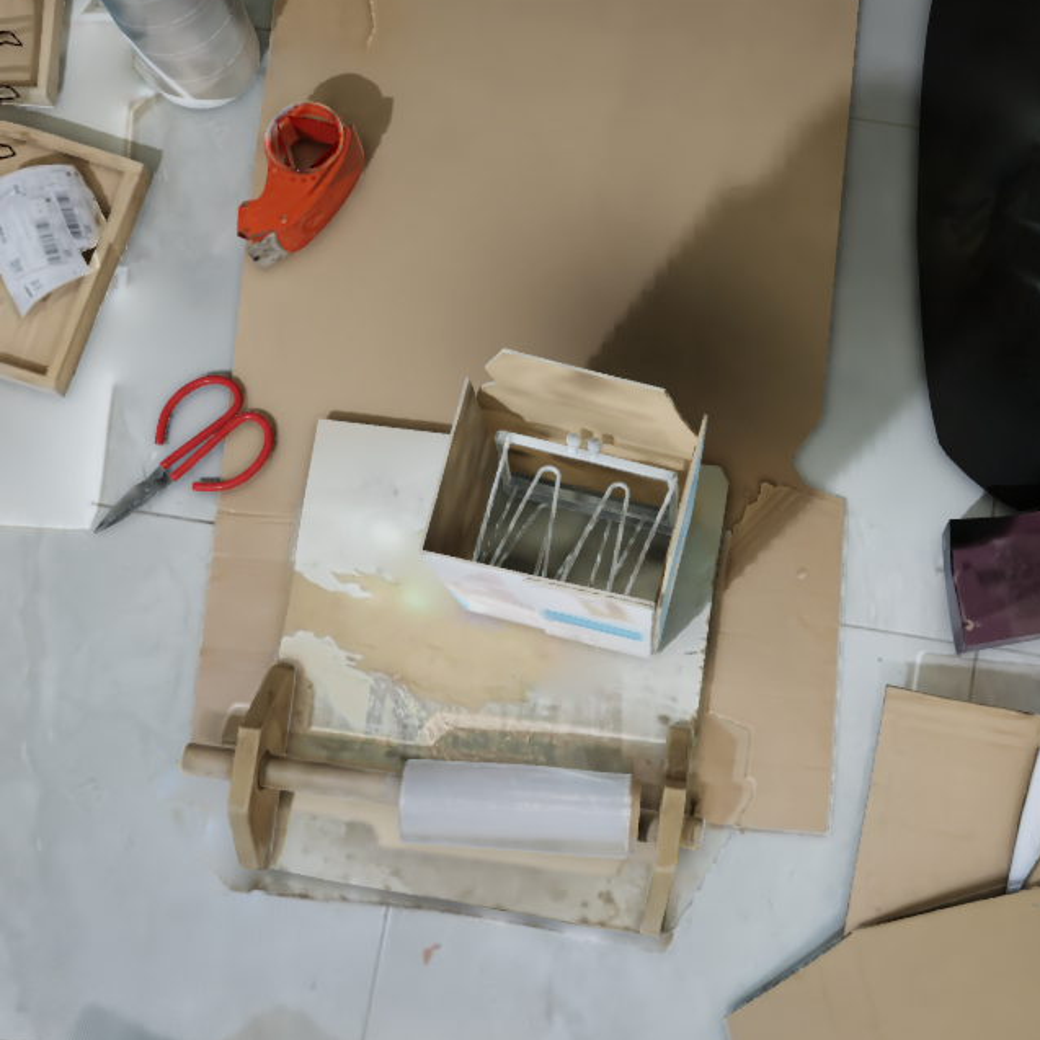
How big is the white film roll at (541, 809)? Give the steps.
True size: about 21.2 cm
Edge pixels: (400, 799), (638, 816)
Size in pixels = sqrt((638 - 400)^2 + (816 - 799)^2) = 239 px
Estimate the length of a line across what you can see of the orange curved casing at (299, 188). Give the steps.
True size: about 16.0 cm
Edge pixels: (273, 262), (329, 107)
Size in pixels = sqrt((329 - 273)^2 + (262 - 107)^2) = 165 px
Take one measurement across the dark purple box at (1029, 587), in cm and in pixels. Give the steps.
True size: about 11.7 cm
Edge pixels: (1019, 514), (1036, 639)
Size in pixels = sqrt((1036 - 1019)^2 + (639 - 514)^2) = 126 px
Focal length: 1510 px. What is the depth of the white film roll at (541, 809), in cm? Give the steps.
Depth = focal length * true size / size in pixels = 1510 * 21.2 / 239 = 133.9 cm
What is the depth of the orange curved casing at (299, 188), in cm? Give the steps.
Depth = focal length * true size / size in pixels = 1510 * 16.0 / 165 = 146.4 cm
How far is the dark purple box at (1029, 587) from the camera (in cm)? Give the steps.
Depth = focal length * true size / size in pixels = 1510 * 11.7 / 126 = 140.2 cm
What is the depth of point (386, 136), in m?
1.532
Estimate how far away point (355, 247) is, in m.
1.515
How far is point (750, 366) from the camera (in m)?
1.494
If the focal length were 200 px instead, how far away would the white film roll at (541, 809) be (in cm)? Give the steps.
Depth = focal length * true size / size in pixels = 200 * 21.2 / 239 = 17.7 cm
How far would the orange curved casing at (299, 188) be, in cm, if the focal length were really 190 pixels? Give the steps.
Depth = focal length * true size / size in pixels = 190 * 16.0 / 165 = 18.4 cm
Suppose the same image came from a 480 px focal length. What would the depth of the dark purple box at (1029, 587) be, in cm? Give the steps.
Depth = focal length * true size / size in pixels = 480 * 11.7 / 126 = 44.6 cm
